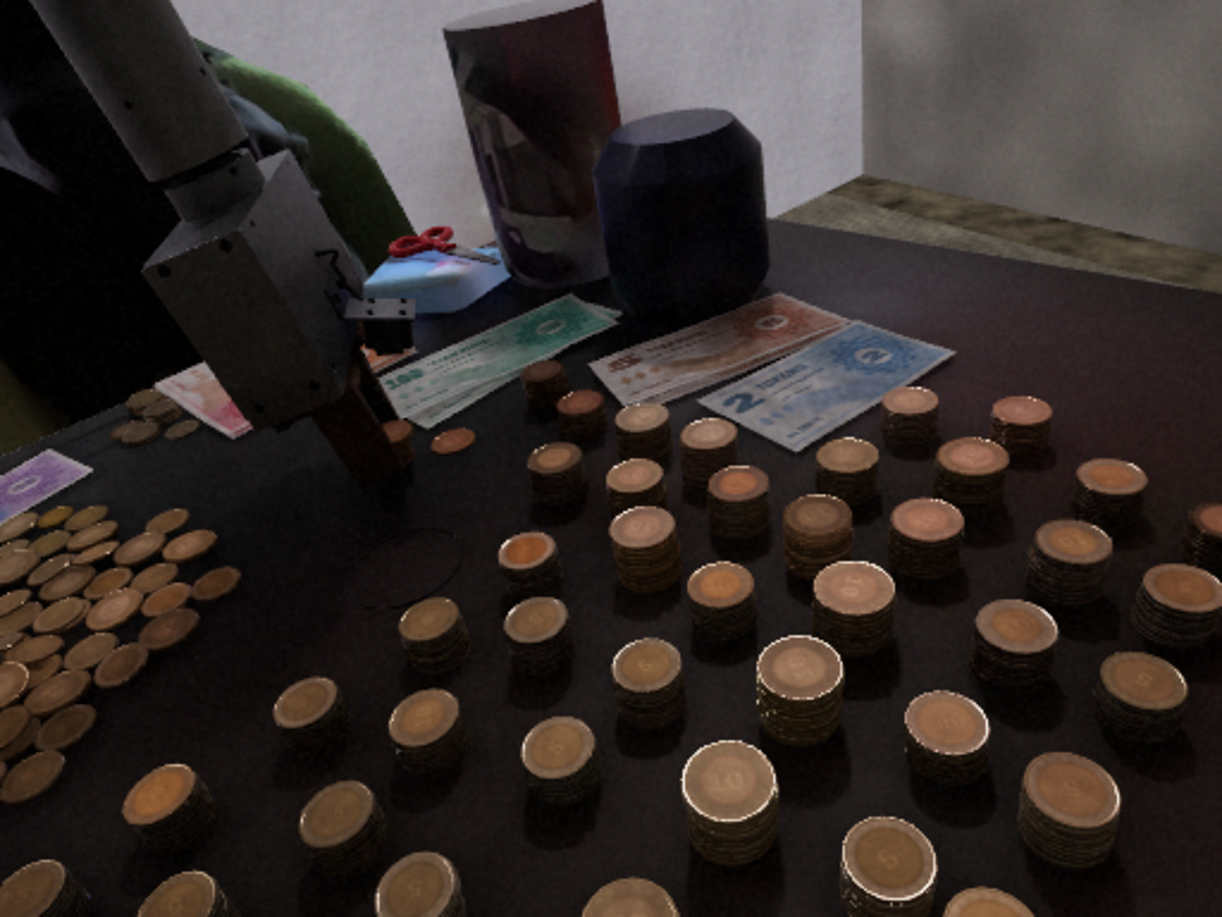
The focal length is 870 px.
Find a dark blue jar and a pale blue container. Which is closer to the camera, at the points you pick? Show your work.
Dark blue jar: at (712, 170), depth ≈ 52.3 cm
Pale blue container: at (428, 271), depth ≈ 69.8 cm
Depths: 52.3 < 69.8
Closer to the camera: dark blue jar
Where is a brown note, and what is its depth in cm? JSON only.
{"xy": [729, 349], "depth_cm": 53.9}
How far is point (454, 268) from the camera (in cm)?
69.3
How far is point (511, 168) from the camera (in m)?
0.626
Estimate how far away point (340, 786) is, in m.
0.294
